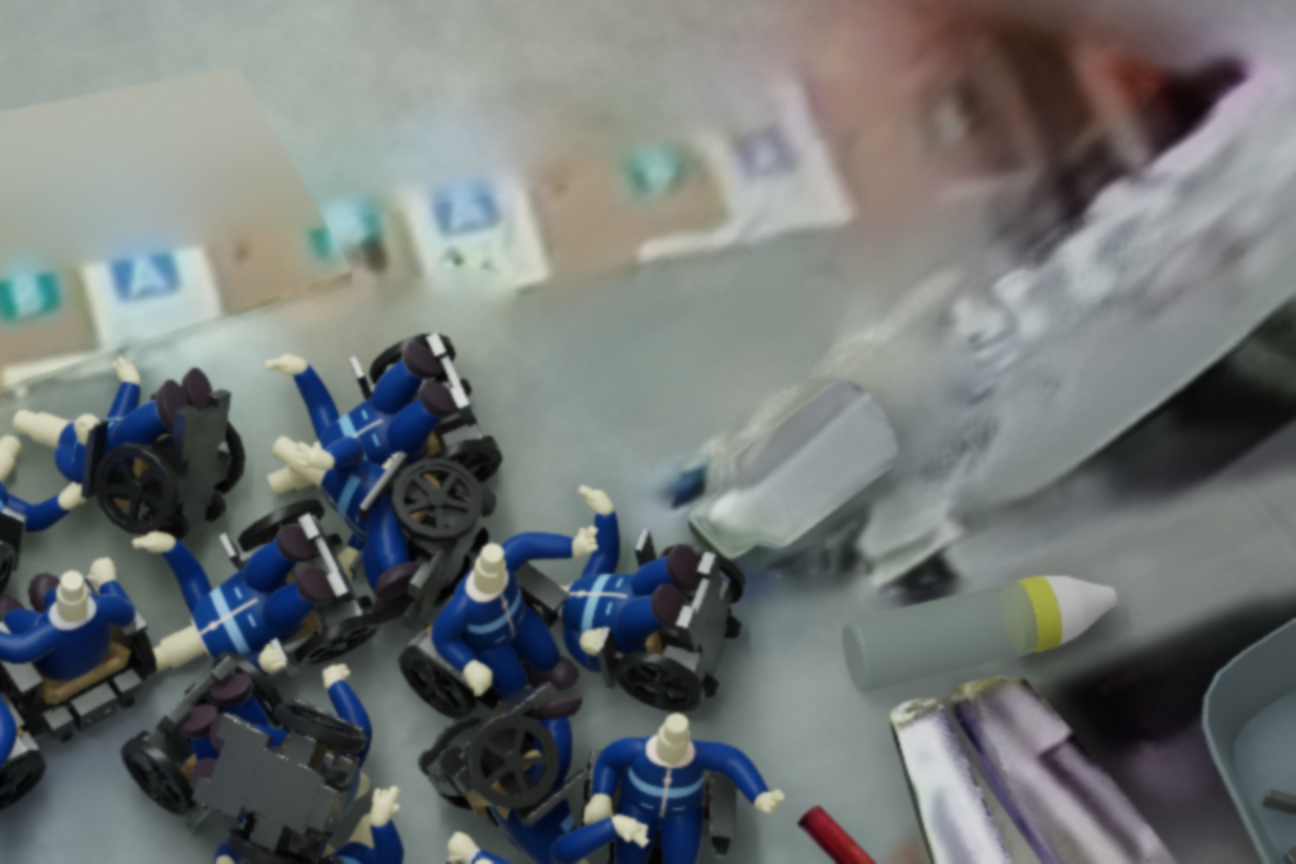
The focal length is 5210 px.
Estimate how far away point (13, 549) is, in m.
1.45
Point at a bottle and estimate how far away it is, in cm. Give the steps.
Location: (775, 471)
Opposite edges: (759, 436), (821, 519)
Size in pixels = √((821 - 759)² + (519 - 436)²) = 104 px
True size ≈ 3.0 cm
Depth = focal length · true size / size in pixels = 5210 · 3.0 / 104 = 150.3 cm
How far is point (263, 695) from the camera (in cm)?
142.7
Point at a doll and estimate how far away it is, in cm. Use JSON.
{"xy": [307, 579], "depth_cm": 142.4}
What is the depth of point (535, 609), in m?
1.46
